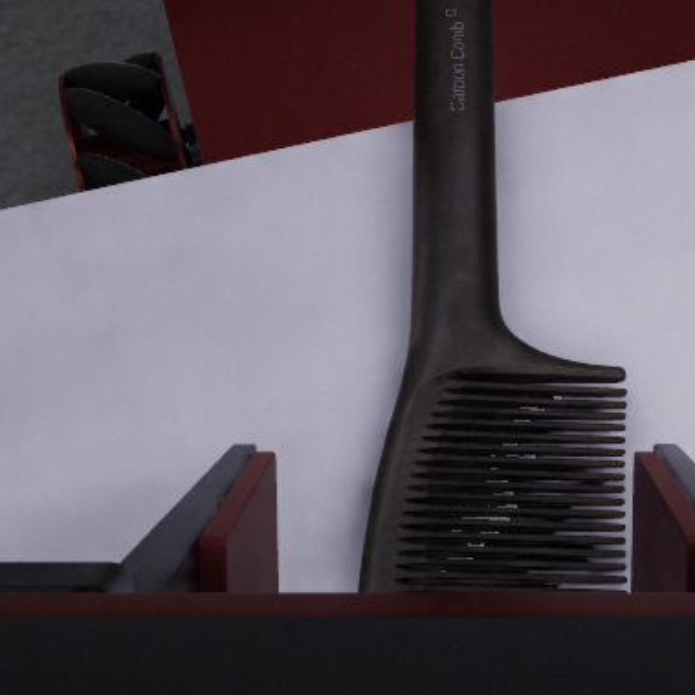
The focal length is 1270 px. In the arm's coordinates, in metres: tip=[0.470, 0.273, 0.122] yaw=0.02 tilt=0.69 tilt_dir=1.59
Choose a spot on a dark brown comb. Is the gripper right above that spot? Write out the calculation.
Dark brown comb: at (437, 494)
Going straight down, the gripper lands at: (453, 646)
Offset right in the image ≈ -0.003 m
Offset up in the image ≈ 0.030 m
Image right, in the arm's axes = (cos(yaw), sin(yaw)) = (cos(0.02), sin(0.02)) = (1.000, 0.020)
Image up, in the arm's axes = (-sin(yaw), cos(yaw)) = (-0.020, 1.000)
Move = offset right · image right + offset up · image up = -0.003 · (1.000, 0.020) + 0.030 · (-0.020, 1.000) = (-0.004, 0.030) m
Goal = tip + move = (0.470, 0.273) + (-0.004, 0.030) = (0.466, 0.303) m
Distance to move = √((-0.004)² + 0.030²) = 0.030 m
Lined up (within 0.02 m)? 0.030 ≥ 0.02, so no
